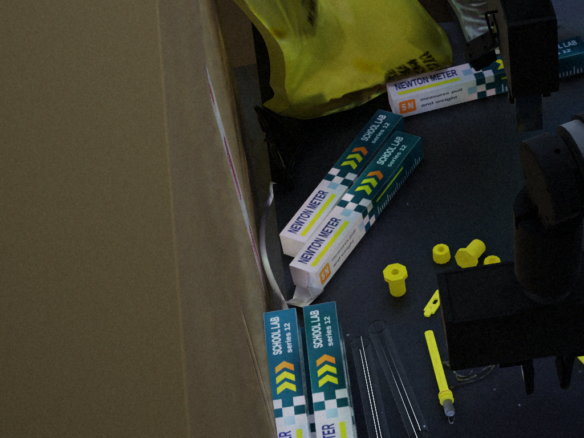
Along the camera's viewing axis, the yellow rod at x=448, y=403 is 1.3 m out.
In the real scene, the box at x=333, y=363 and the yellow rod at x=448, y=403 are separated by 0.1 m, point to point.
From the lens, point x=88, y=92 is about 0.9 m away.
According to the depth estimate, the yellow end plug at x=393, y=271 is 1.4 m from the camera.
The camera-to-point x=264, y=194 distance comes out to 1.7 m.
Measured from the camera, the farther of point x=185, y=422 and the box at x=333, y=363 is the box at x=333, y=363.
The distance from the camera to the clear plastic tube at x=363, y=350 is 1.3 m.
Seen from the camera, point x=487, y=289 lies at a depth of 1.0 m.
